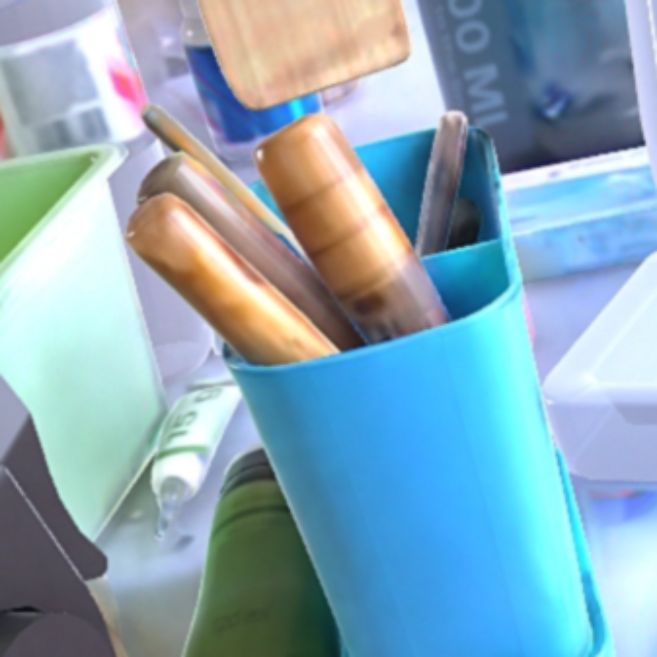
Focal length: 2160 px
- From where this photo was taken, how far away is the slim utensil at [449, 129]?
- That's 66.3cm.
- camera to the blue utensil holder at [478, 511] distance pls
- Maybe 56.1cm.
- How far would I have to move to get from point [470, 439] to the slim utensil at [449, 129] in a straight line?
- Best guess: 14.3cm.
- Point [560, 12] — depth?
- It's about 92.9cm away.
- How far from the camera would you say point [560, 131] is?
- Depth: 94.9cm.
